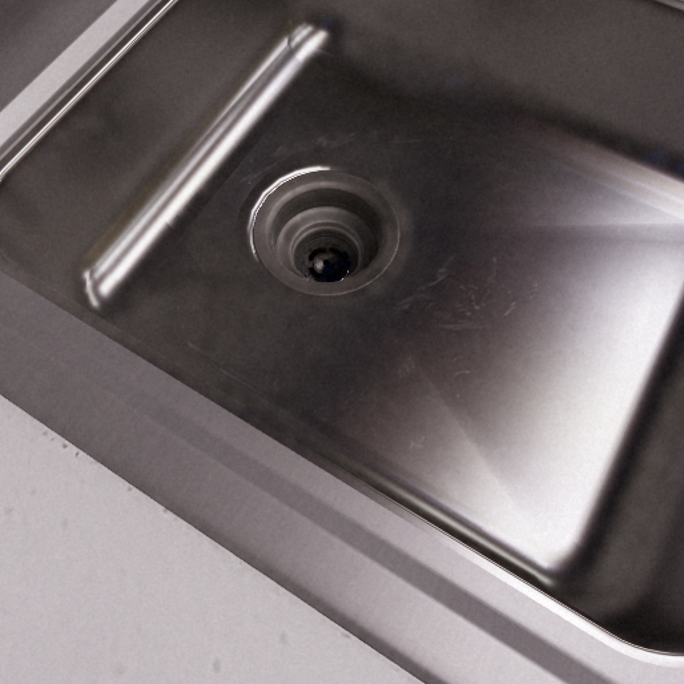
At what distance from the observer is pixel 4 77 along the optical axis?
13.57 inches

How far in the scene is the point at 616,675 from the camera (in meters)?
0.244

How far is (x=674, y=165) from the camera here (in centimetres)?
46.8

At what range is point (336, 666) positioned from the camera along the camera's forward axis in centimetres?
24.1

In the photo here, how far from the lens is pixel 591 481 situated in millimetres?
393

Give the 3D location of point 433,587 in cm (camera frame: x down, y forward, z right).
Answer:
(9.8, 24.9, 3.6)

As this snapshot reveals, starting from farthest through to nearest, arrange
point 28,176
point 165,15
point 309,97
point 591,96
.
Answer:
point 309,97 → point 591,96 → point 165,15 → point 28,176

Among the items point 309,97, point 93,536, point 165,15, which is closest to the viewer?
point 93,536

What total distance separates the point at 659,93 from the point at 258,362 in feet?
1.099

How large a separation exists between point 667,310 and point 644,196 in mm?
95

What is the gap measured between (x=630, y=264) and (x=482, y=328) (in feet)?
0.396

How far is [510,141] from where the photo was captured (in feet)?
1.618

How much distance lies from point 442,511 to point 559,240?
0.723 ft

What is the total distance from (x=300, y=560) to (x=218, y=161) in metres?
0.336

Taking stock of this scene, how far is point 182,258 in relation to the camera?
0.450 metres

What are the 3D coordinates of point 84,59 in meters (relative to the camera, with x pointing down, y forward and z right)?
(-0.171, 0.360, -0.156)

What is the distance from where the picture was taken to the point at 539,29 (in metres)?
0.440

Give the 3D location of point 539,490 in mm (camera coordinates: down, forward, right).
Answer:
(92, 390, 122)

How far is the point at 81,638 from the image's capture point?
0.242 metres

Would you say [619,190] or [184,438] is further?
[619,190]

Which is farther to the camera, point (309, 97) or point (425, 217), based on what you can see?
point (309, 97)

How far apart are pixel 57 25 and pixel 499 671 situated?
0.411 meters

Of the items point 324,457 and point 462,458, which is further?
point 462,458
